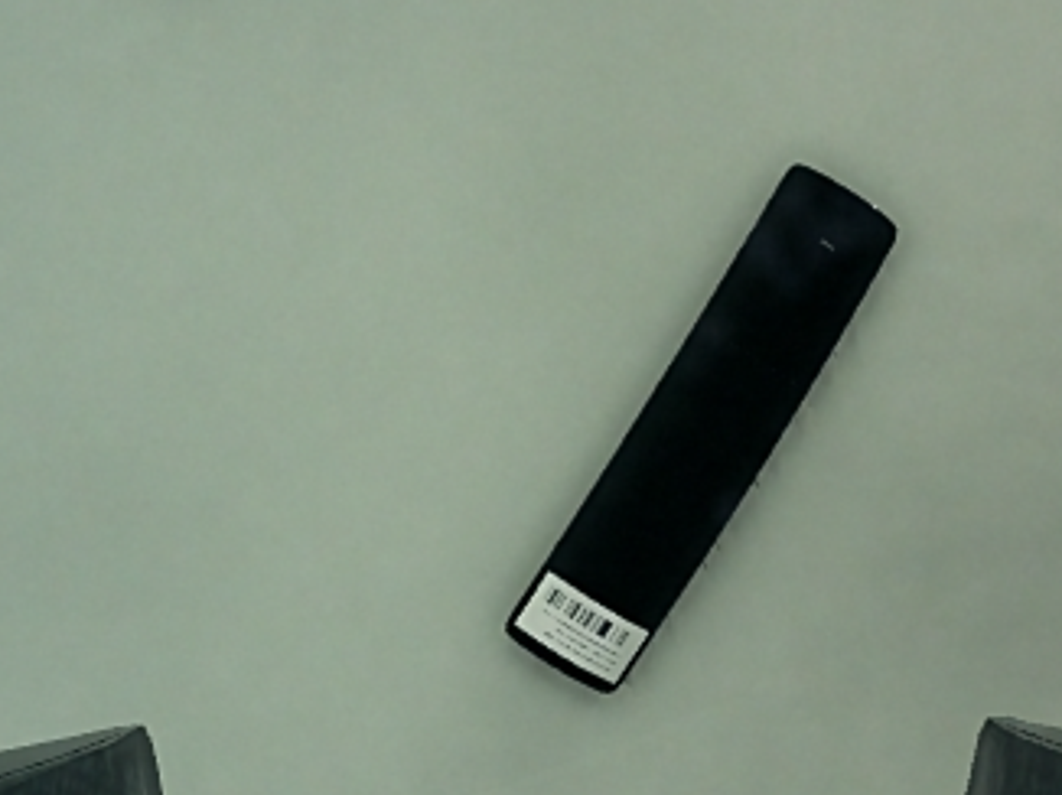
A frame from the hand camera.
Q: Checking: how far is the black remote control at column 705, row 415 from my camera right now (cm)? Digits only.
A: 24.7
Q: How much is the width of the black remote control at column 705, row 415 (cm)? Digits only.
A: 3.5
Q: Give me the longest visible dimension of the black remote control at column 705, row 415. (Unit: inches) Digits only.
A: 5.8
